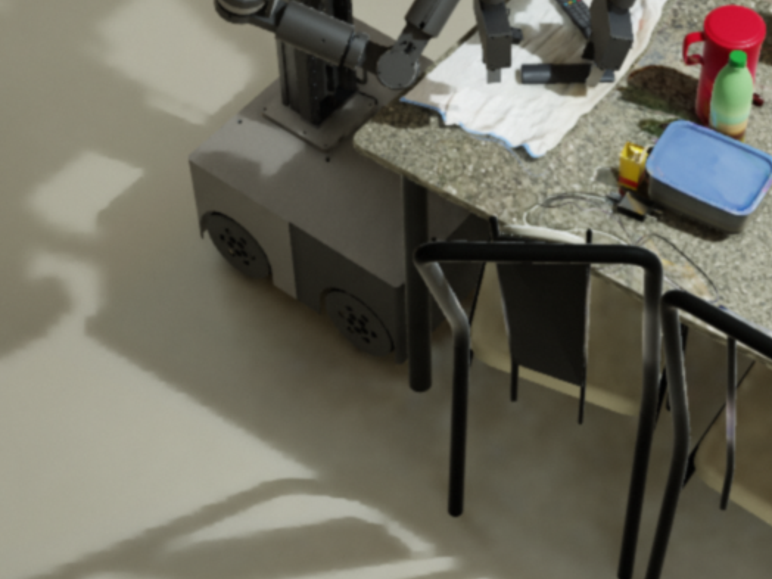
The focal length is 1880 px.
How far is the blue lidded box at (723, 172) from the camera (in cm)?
330.6
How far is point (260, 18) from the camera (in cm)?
320.9
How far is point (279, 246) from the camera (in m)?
3.963
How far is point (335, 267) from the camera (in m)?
3.863
